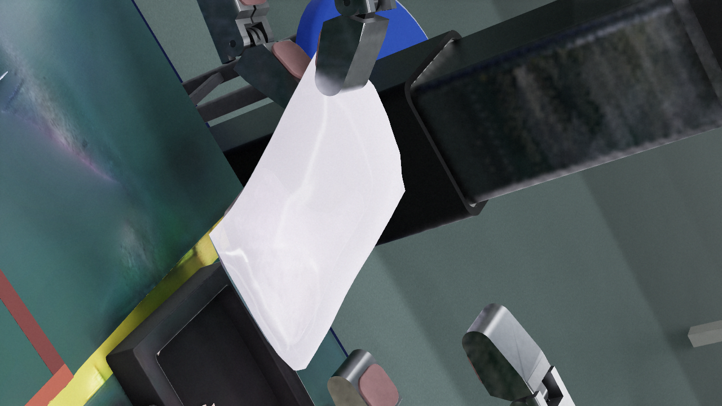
- What's the z-distance of pixel (621, 71) from the camera in mm? Just the number.
= 1101
- How far away does the translucent bag seen at (271, 229) sit from the point where this was shot in mm? Just the number.
= 798
- Quick one: depth of pixel (712, 92) in mm? Just the number.
= 1078
- What's the camera depth reading for pixel (533, 62) in mm? Just the number.
= 1129
- Of pixel (25, 255) and pixel (436, 167), which lies nearer to the camera?
= pixel (25, 255)
- Camera-to-pixel (637, 122) range in mm? Just the number.
= 1118
